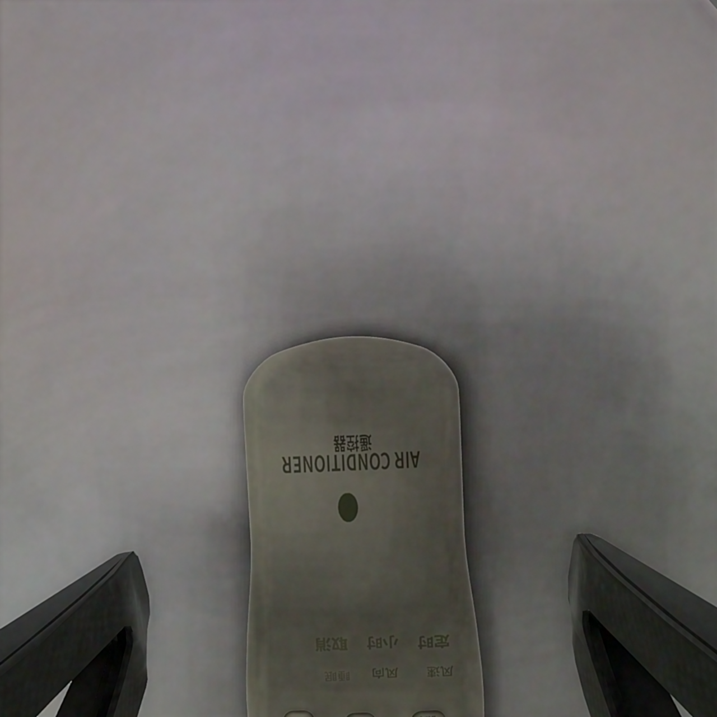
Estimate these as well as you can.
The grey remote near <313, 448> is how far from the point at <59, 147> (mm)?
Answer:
Somewhere around 89 millimeters.
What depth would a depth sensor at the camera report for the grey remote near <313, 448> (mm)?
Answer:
About 104 millimeters.
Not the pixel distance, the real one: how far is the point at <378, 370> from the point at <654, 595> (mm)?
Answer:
About 57 millimeters, straight-line.
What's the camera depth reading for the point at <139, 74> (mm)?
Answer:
Somewhere near 117 millimeters.
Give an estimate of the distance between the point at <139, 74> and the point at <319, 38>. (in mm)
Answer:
Estimated: 41 millimeters.
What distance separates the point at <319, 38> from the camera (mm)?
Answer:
Estimated at 117 millimeters.
